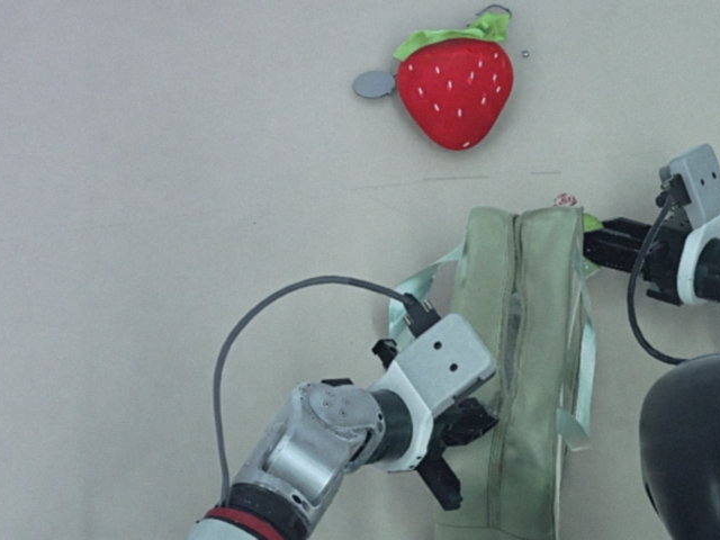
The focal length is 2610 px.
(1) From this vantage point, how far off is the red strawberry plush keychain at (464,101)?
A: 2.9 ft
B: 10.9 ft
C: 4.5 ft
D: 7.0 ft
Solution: D
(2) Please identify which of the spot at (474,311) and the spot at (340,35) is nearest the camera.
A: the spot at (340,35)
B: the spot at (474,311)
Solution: B
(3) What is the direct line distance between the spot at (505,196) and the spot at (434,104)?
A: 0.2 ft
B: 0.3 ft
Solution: B
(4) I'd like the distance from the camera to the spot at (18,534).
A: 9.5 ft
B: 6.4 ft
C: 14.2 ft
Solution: B
